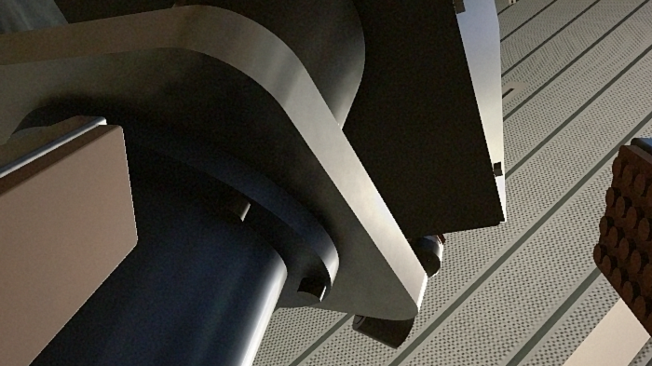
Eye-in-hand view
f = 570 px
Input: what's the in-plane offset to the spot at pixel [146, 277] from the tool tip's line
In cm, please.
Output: Left: 6.5 centimetres, down: 5.0 centimetres.
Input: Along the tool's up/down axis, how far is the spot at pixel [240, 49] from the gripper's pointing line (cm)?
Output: Up: 1.6 centimetres.
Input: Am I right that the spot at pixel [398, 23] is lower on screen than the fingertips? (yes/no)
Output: No.
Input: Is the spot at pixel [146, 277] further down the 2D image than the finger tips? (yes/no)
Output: Yes.
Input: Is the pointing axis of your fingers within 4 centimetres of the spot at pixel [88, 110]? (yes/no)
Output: No.
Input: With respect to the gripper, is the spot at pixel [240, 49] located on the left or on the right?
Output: Left.
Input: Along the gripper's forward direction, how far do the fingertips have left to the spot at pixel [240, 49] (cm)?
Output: 4.5 centimetres.
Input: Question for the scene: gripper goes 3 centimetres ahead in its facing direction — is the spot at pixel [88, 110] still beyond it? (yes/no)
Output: Yes.
